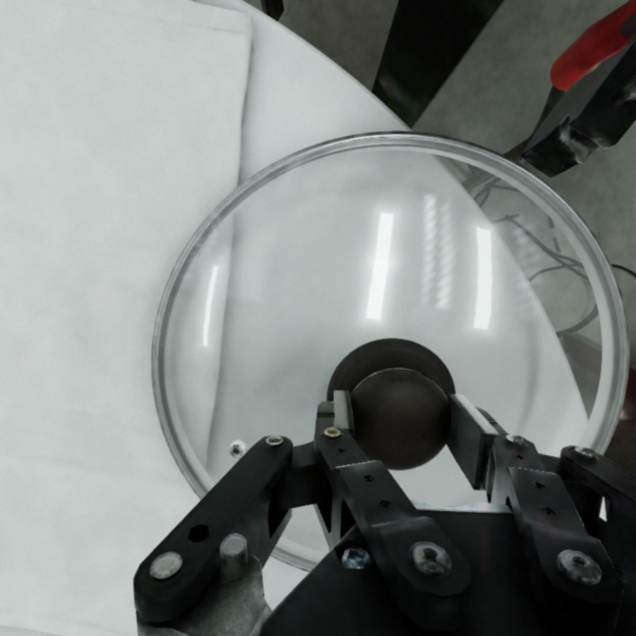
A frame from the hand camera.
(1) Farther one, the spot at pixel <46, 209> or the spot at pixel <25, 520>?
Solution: The spot at pixel <25, 520>.
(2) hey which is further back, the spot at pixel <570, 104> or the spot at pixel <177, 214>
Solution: The spot at pixel <177, 214>.
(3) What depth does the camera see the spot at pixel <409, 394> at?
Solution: 14.9 centimetres.
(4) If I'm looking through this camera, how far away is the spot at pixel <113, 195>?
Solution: 21.2 centimetres.
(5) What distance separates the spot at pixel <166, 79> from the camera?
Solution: 20.0 centimetres.
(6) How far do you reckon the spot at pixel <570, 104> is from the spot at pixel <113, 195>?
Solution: 23.5 centimetres.
